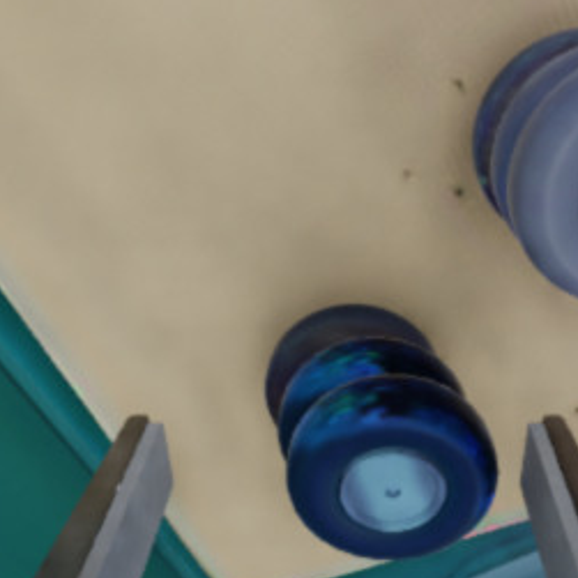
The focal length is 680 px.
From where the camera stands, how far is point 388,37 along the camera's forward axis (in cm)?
13.8

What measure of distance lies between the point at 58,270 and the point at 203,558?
3.92 inches

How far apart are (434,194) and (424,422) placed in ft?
0.175

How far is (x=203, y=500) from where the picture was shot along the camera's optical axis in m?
0.200

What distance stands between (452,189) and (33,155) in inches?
3.66

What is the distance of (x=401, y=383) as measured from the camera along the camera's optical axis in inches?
5.20

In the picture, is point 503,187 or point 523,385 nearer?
point 503,187

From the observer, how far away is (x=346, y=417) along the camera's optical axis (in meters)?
0.129

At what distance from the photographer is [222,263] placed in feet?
0.541

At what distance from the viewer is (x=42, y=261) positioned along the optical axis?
17.0 cm

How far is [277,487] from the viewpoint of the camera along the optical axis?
0.640ft

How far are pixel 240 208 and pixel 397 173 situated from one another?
0.037m

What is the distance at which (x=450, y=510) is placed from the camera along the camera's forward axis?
137 millimetres

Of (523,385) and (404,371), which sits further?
(523,385)

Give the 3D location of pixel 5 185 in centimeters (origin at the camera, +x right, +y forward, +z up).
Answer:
(-6.3, 16.2, 2.3)

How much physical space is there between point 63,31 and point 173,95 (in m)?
0.024

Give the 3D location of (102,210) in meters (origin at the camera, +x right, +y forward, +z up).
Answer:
(-0.042, 0.162, 0.018)

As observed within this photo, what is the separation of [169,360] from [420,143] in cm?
8.4

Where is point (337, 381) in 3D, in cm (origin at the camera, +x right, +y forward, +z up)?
(1.0, 14.2, -1.9)

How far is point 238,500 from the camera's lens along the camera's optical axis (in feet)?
0.652
